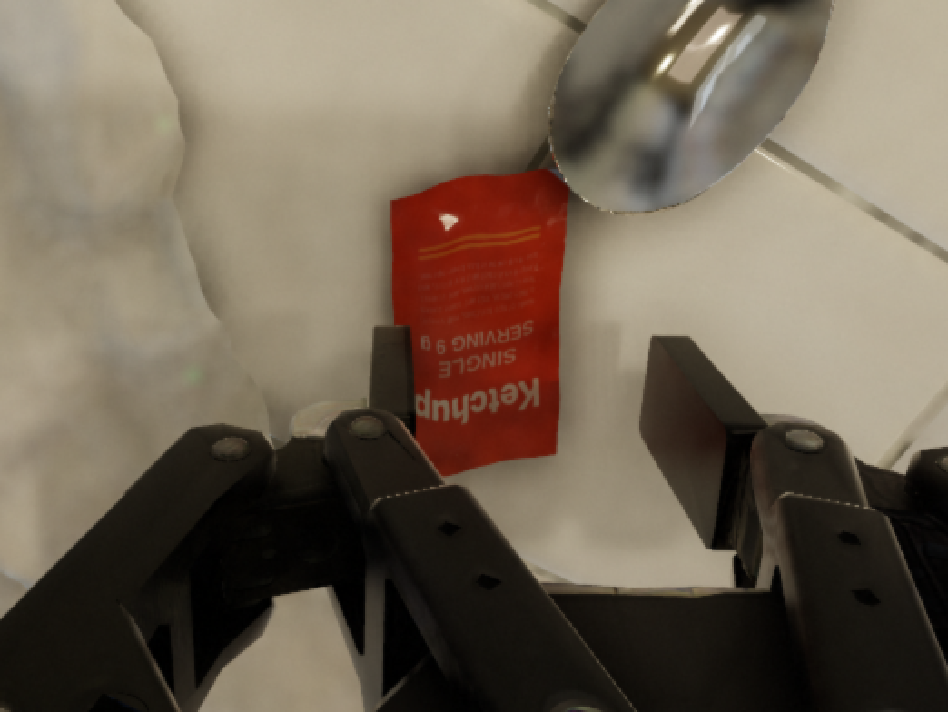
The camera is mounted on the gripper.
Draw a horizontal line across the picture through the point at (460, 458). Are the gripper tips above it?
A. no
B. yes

B. yes

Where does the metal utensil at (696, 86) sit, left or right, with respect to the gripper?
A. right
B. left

A. right

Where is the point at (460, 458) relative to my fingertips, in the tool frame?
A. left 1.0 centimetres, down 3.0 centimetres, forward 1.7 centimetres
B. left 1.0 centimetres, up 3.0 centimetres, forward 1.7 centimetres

A. left 1.0 centimetres, down 3.0 centimetres, forward 1.7 centimetres

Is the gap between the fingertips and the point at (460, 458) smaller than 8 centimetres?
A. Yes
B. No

A. Yes

